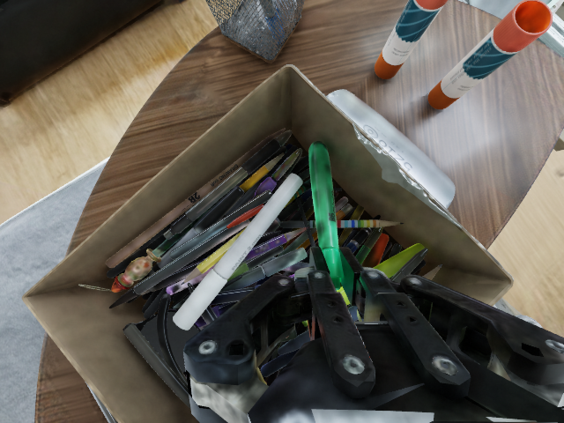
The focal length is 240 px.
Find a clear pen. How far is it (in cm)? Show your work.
Pixel: (211, 196)
Edges: (165, 236), (291, 131)
Apparent span = √((291 - 165)² + (236 - 131)²) = 164 px
Real span ≈ 14.0 cm
Distance from the camera = focal length × real span / apparent span = 240 × 14.0 / 164 = 20.5 cm
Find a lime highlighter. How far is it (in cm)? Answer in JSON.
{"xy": [388, 265], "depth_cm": 20.1}
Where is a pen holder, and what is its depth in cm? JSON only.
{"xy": [249, 20], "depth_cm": 27.9}
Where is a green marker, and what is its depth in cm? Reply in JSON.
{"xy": [329, 248], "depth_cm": 16.0}
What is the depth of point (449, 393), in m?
0.06
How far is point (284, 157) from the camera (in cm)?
22.9
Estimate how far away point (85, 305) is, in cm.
18.0
